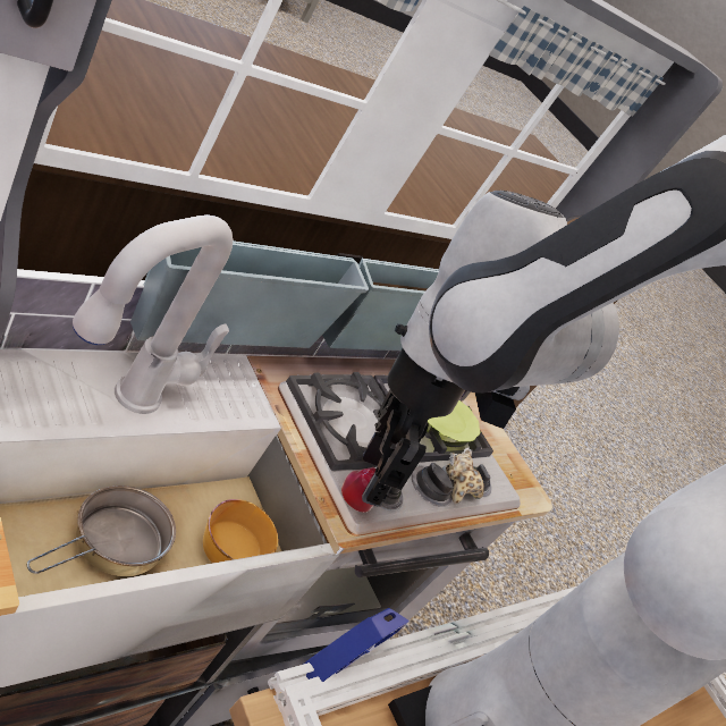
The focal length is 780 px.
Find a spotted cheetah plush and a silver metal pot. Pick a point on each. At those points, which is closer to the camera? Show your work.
Spotted cheetah plush: at (456, 469), depth ≈ 95.3 cm
Silver metal pot: at (128, 542), depth ≈ 80.5 cm
Compare the depths: 80.5 < 95.3
Answer: silver metal pot
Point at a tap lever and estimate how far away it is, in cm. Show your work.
Pixel: (199, 364)
Opposite edges: (180, 372), (229, 330)
Apparent span = √((229 − 180)² + (372 − 330)²) = 65 px
True span ≈ 6.7 cm
Distance = focal length × true span / apparent span = 780 × 6.7 / 65 = 80.4 cm
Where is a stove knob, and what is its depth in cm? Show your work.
Pixel: (432, 483)
Opposite edges: (422, 469), (449, 496)
Apparent span = √((449 − 422)² + (496 − 469)²) = 38 px
True span ≈ 4.5 cm
Distance = focal length × true span / apparent span = 780 × 4.5 / 38 = 92.4 cm
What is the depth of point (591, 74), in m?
0.837
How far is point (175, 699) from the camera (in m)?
1.079
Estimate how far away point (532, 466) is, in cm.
211.8
